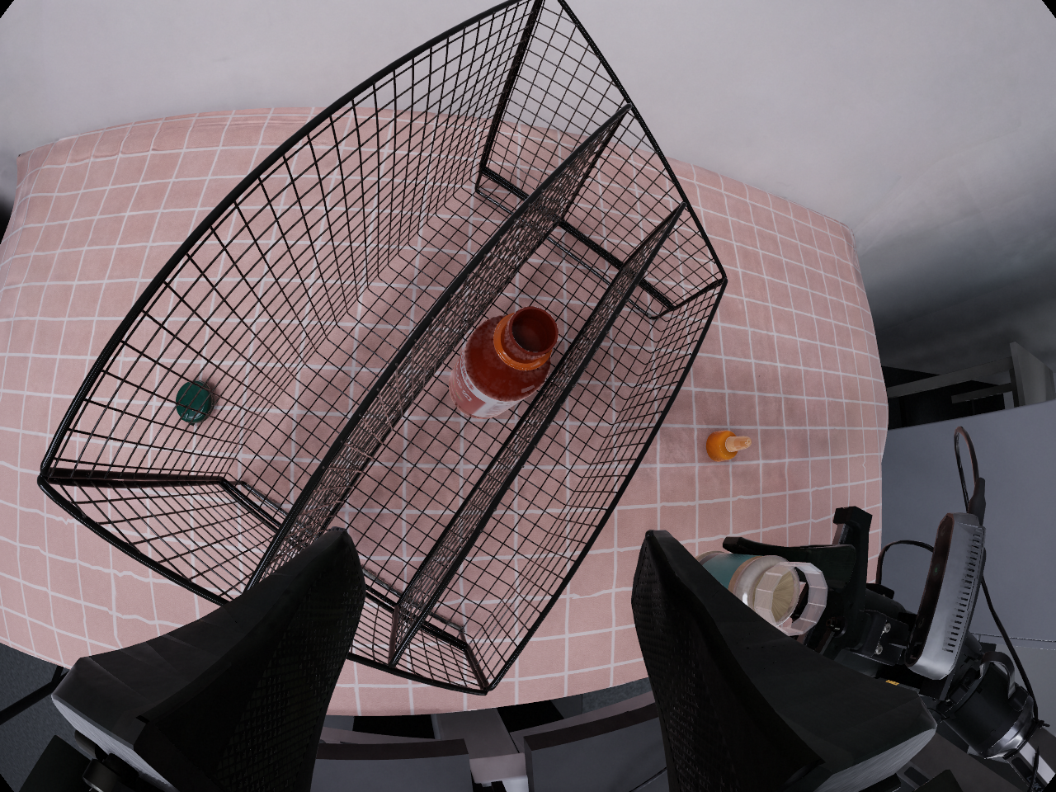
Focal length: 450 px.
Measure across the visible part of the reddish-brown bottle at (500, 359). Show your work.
Real span ≈ 4.9 cm
Opposite edges: (467, 342), (543, 382)
Span in pixels = √((543 - 467)² + (382 - 342)²) = 86 px
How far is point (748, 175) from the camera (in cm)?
52.4
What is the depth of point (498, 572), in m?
0.360
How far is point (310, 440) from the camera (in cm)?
33.6
